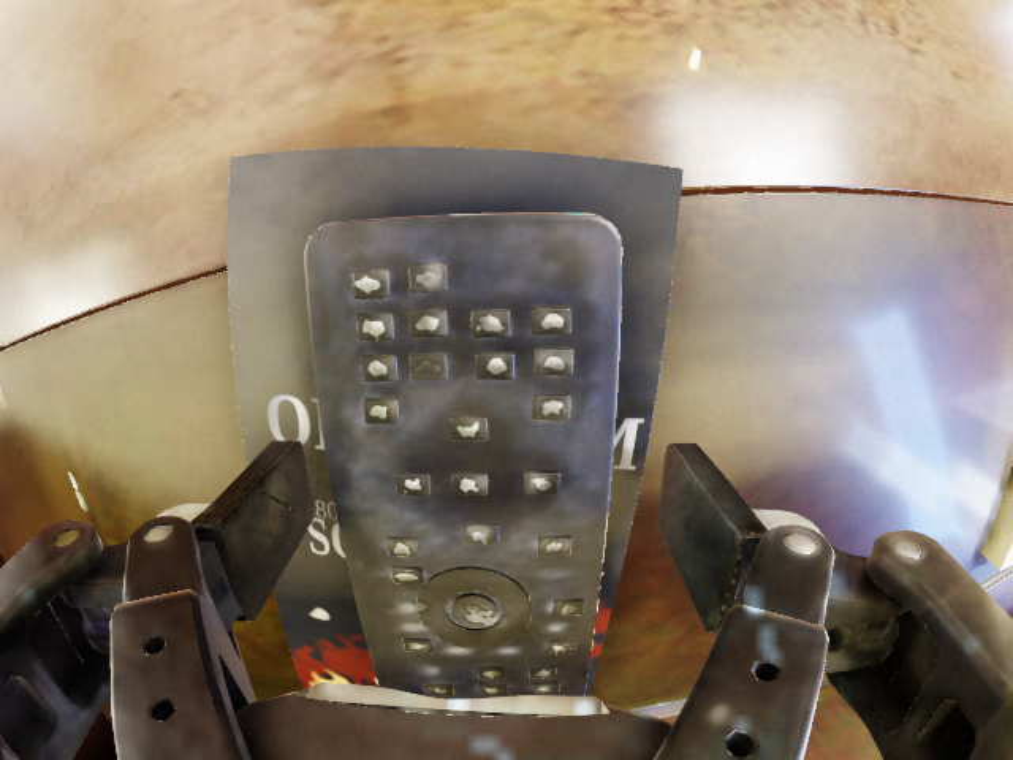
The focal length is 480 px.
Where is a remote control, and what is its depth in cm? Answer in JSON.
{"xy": [429, 421], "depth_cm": 9.0}
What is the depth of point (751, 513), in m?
0.07
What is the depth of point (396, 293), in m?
0.08
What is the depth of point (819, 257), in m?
0.13
